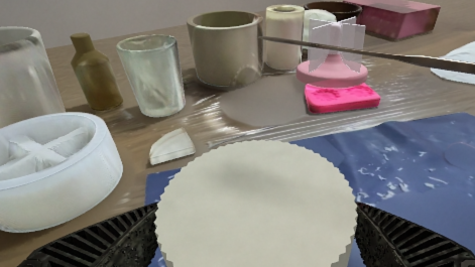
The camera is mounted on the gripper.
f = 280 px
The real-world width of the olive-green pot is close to 90 millimeters.
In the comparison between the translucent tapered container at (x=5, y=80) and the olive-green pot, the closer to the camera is the translucent tapered container.
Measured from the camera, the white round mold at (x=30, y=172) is 193 millimeters away.
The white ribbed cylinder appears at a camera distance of 105 millimeters.
